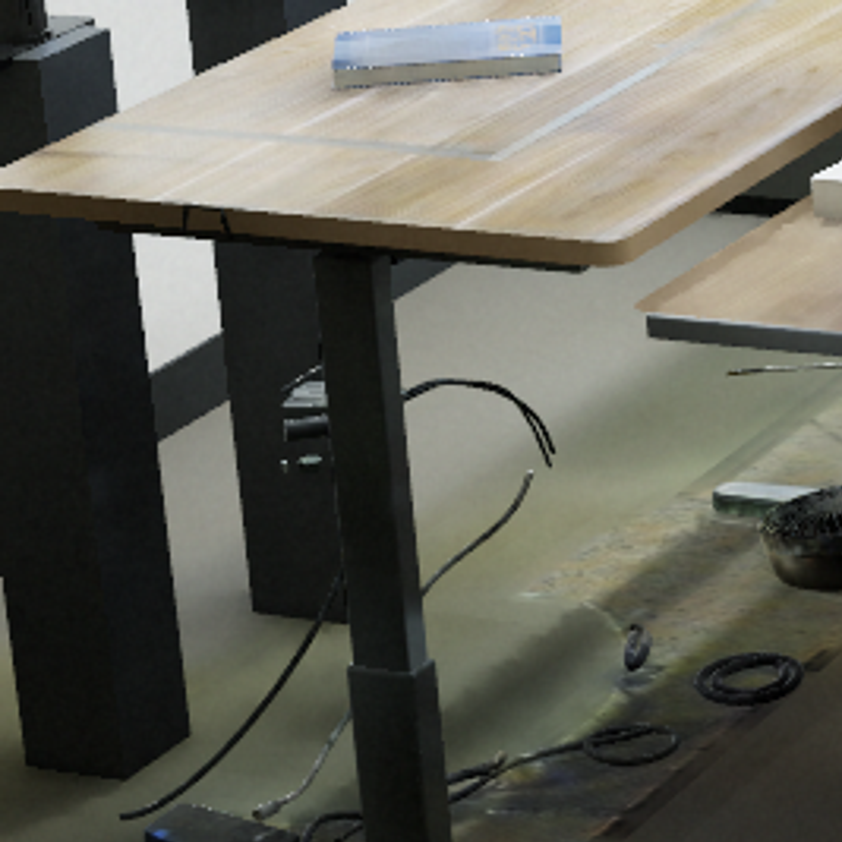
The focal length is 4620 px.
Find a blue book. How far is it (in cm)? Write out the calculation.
Position in the image: (493, 45)
Edges: (331, 61), (560, 43)
Span in pixels = √((560 − 331)² + (61 − 43)²) = 230 px
True span ≈ 24.3 cm
Distance = focal length × true span ÷ span in pixels = 4620 × 24.3 ÷ 230 = 488.1 cm
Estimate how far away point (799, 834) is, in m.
5.12
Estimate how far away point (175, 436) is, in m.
6.51
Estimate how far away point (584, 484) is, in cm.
622.2
